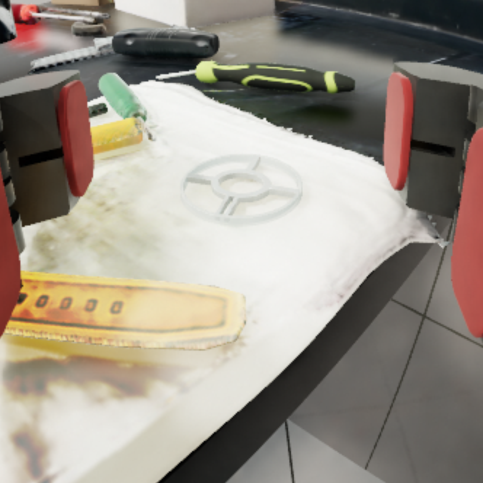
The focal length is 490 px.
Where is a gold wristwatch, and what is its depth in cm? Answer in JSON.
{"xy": [182, 312], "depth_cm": 12.5}
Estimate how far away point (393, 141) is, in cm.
14.2
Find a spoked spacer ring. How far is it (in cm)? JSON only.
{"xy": [237, 197], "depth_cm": 16.6}
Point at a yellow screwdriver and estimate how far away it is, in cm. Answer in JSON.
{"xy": [108, 133], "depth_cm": 19.9}
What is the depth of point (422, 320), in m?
0.602
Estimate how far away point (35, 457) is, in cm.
9.7
